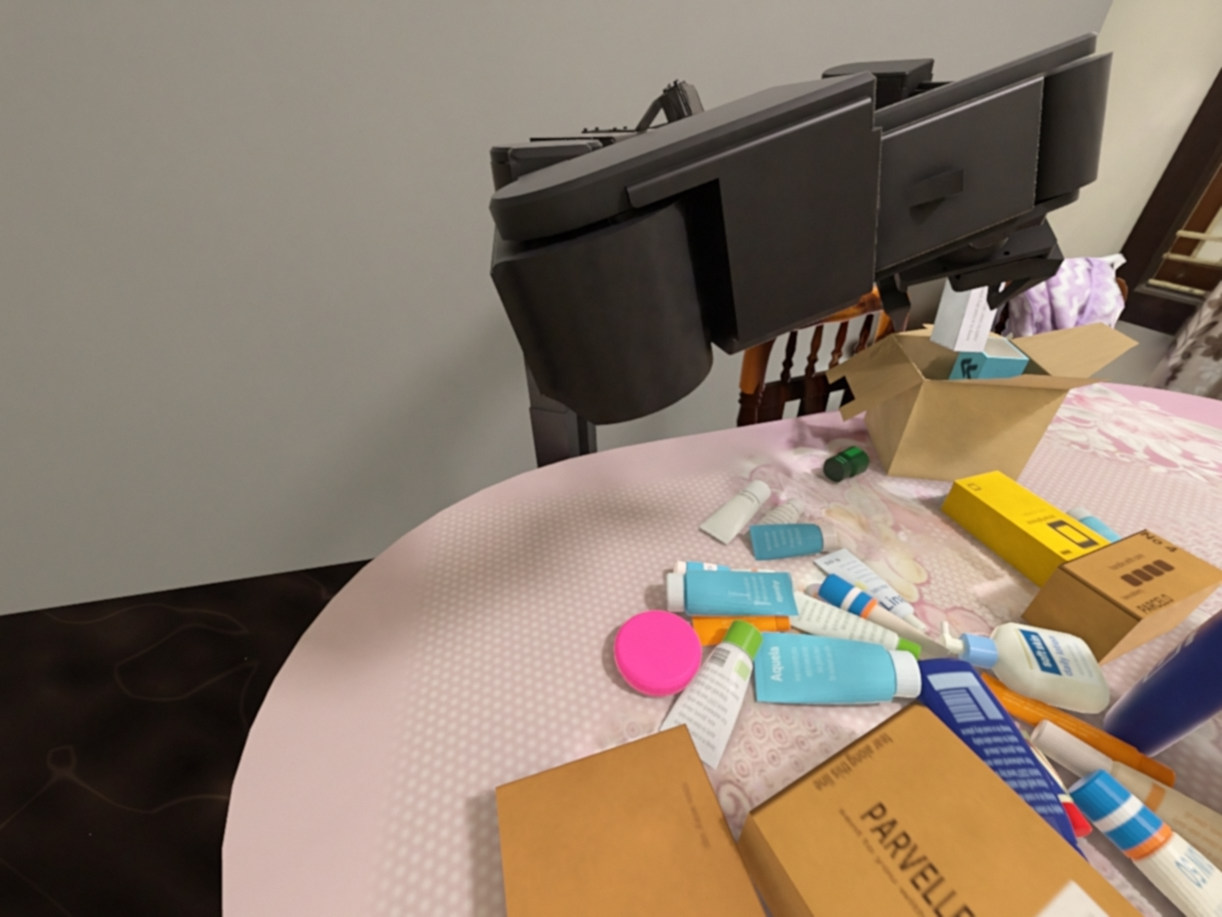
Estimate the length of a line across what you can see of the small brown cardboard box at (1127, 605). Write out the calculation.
Physical size ≈ 12.0 cm
Edge pixels: (1097, 548), (1146, 642)
Size in pixels = sqrt((1146 - 1097)^2 + (642 - 548)^2) = 106 px
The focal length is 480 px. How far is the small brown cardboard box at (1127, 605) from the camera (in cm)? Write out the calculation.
Distance from the camera = focal length * physical size / size in pixels = 480 * 12.0 / 106 = 54.3 cm
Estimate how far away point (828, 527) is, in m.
0.697
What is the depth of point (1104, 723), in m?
0.500
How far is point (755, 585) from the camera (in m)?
0.611
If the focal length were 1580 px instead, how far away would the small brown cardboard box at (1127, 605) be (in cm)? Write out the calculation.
Distance from the camera = focal length * physical size / size in pixels = 1580 * 12.0 / 106 = 178.9 cm
